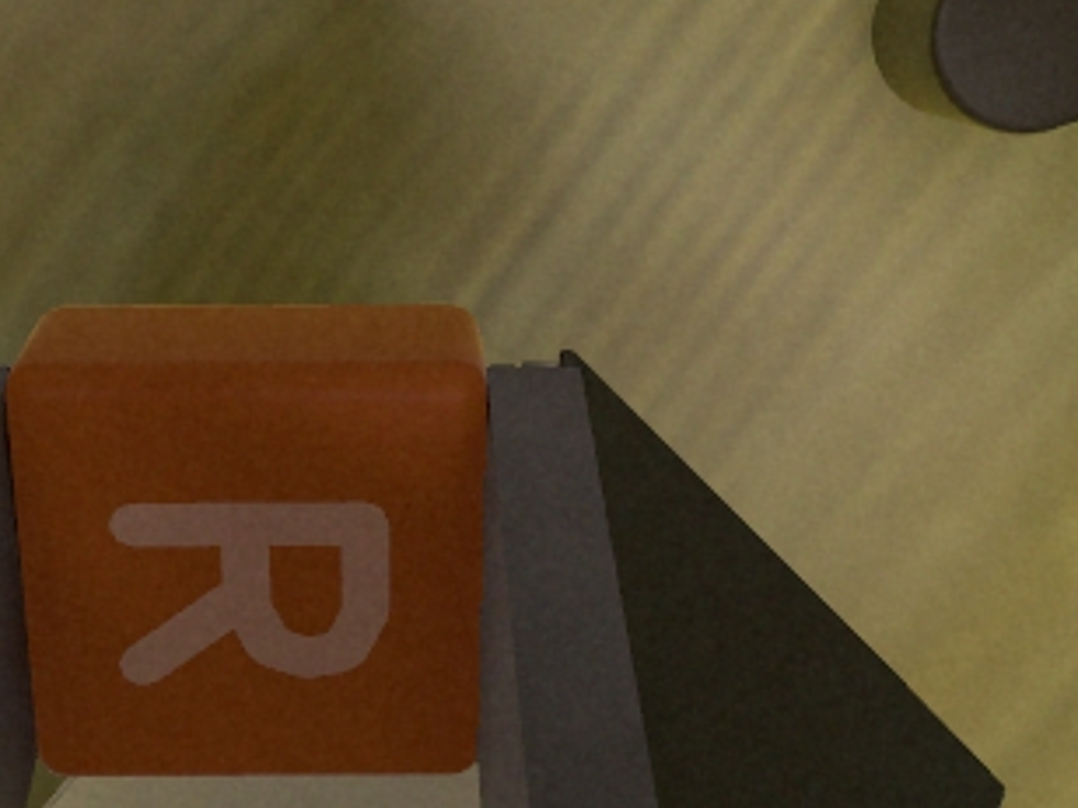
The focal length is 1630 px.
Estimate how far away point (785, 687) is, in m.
0.082
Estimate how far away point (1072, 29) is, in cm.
22.1
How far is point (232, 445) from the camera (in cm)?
10.3
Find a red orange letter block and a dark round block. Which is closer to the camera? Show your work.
Red orange letter block: at (316, 543), depth ~ 10.6 cm
Dark round block: at (985, 12), depth ~ 22.1 cm
Depths: 10.6 < 22.1
Closer to the camera: red orange letter block
